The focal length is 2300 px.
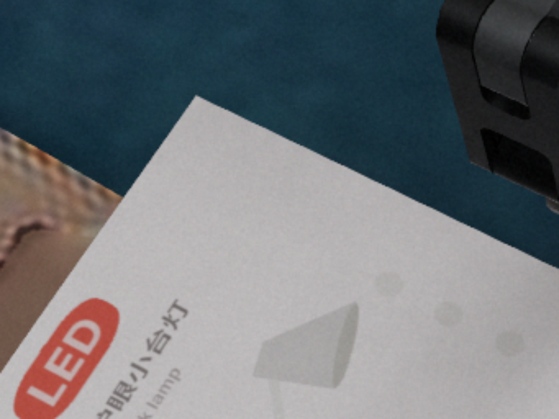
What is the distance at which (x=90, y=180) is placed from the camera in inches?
25.49

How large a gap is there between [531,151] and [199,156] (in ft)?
0.475

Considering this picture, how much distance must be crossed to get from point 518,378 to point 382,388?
0.103 feet

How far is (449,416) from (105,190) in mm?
158

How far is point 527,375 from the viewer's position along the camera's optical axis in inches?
20.88

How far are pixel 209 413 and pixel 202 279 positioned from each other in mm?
35

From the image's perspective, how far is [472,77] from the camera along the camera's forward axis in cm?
40.5

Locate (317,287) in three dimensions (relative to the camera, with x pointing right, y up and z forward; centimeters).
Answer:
(0.9, -1.8, 54.3)

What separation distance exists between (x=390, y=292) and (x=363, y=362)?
19 mm

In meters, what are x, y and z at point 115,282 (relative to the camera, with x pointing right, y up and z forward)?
(-0.039, -0.017, 0.545)

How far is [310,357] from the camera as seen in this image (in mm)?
534

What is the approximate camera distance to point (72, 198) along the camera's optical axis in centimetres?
64.5

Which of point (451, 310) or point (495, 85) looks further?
point (451, 310)

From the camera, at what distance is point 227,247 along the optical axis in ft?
1.801

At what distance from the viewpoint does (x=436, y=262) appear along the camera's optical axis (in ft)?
1.789

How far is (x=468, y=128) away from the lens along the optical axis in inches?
16.82

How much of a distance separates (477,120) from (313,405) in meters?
0.127

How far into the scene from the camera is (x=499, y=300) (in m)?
0.540

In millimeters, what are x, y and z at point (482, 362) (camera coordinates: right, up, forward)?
(47, -35, 532)
